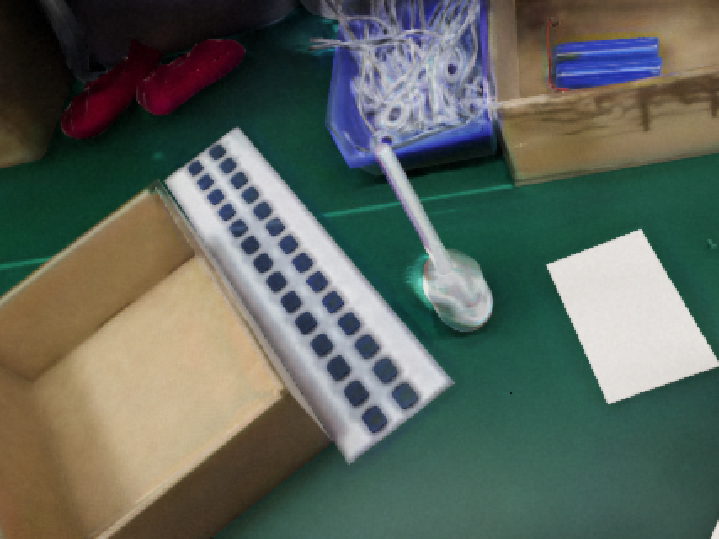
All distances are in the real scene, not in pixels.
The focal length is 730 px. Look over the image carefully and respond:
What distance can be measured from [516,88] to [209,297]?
10.40 inches

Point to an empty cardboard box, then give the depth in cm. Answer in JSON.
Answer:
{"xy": [93, 362], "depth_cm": 53.7}

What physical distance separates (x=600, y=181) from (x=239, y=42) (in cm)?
38.5

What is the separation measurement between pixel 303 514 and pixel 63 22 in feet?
1.678

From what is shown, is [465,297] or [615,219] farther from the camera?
[615,219]

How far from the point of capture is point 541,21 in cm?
55.4

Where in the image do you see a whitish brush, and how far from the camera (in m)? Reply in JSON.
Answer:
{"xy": [445, 268], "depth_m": 0.403}

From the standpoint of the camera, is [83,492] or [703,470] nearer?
[703,470]

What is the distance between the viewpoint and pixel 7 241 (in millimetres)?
661

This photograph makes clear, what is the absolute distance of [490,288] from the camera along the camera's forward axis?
45.1 cm

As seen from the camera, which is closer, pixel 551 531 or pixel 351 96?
pixel 551 531

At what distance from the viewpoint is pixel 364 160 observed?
0.503 m

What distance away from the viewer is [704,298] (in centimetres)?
39.7

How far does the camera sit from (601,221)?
0.447 m

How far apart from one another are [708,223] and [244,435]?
289mm

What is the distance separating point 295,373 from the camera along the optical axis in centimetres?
47.1

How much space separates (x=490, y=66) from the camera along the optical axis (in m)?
0.461

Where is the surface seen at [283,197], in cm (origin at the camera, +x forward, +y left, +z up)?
(56.0, 5.8, 5.5)

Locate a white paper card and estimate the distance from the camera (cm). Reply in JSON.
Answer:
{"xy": [622, 317], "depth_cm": 40.7}

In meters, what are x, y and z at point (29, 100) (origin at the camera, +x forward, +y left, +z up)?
(0.704, 0.312, 0.160)
